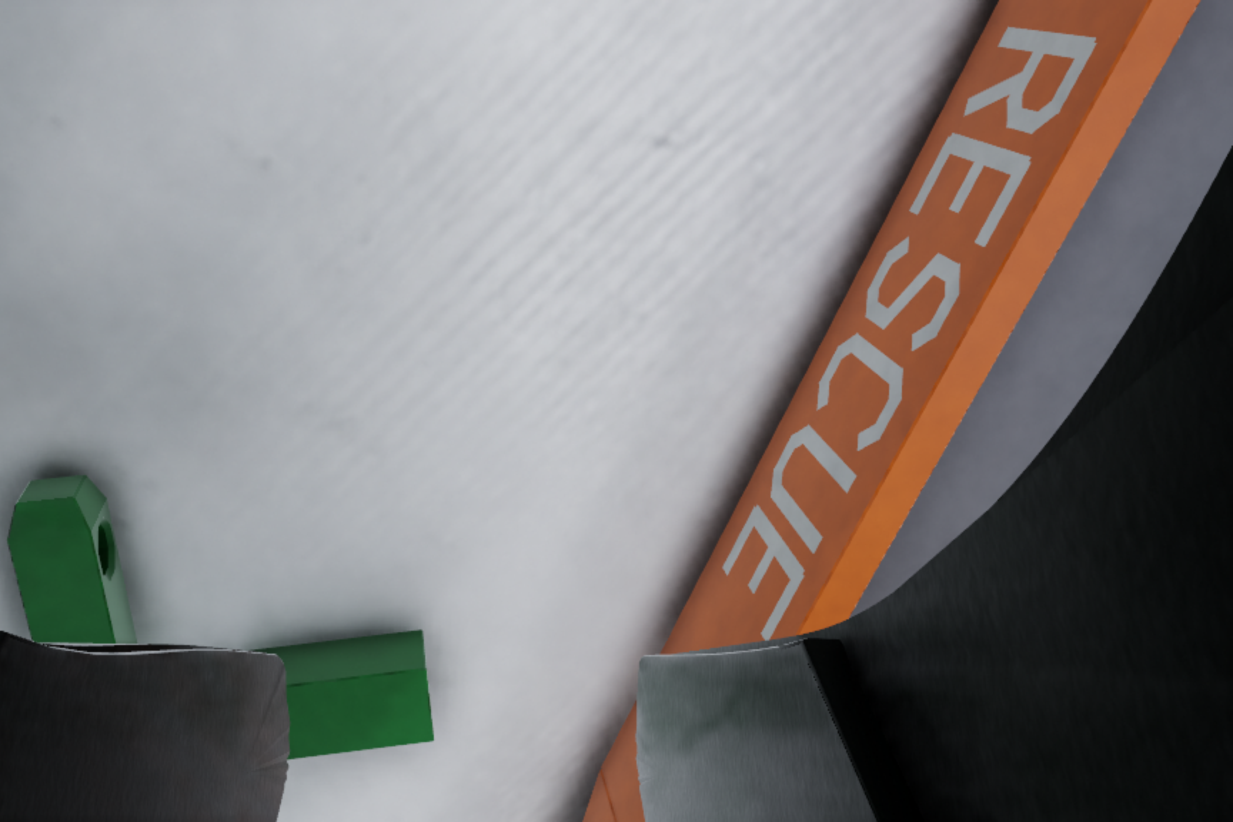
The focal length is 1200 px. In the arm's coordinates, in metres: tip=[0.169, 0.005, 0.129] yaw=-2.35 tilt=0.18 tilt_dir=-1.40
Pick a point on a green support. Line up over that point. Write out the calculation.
Green support: pixel (76, 551)
Going straight down, the gripper lands at: (417, 382)
Offset right in the picture ≈ -0.050 m
Offset up in the picture ≈ -0.020 m
Picture right, in the arm's axes = (cos(yaw), sin(yaw)) = (cos(-2.35), sin(-2.35)) = (-0.703, -0.711)
Picture up, in the arm's axes = (-sin(yaw), cos(yaw)) = (0.711, -0.703)
Move = offset right * picture right + offset up * picture up = -0.050 * (-0.703, -0.711) + (-0.020) * (0.711, -0.703) = (0.021, 0.050) m
Target = tip + move = (0.169, 0.005) + (0.021, 0.050) = (0.190, 0.055) m
Distance to move = sqrt(0.021^2 + 0.050^2) = 0.054 m
Lined up already (within 0.02 m)? 0.054 >= 0.02, so no
